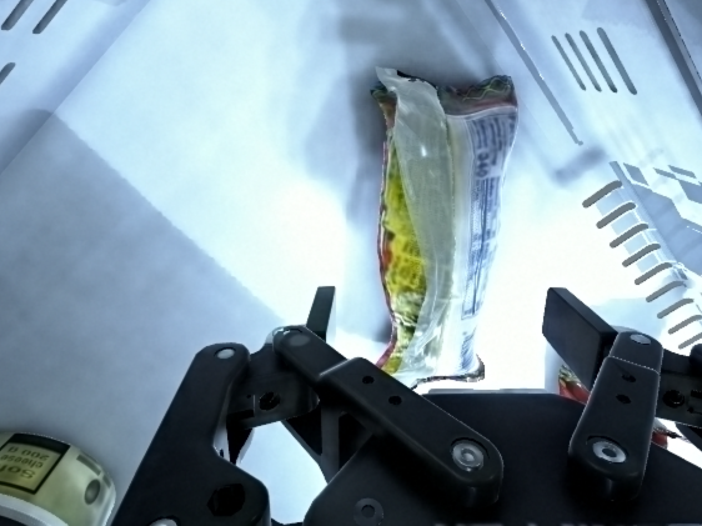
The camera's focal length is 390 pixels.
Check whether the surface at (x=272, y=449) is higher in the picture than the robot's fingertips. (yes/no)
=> No.
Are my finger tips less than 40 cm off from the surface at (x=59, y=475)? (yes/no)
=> yes
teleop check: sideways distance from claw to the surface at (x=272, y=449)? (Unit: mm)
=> 95 mm to the left, approximately.
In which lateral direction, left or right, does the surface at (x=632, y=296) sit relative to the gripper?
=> Looks like right.
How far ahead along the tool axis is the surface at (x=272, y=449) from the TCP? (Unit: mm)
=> I'd say 65 mm.
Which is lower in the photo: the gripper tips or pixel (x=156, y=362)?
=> Pixel (x=156, y=362) is lower in the photo.
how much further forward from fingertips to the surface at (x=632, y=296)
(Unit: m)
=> It's 0.053 m.
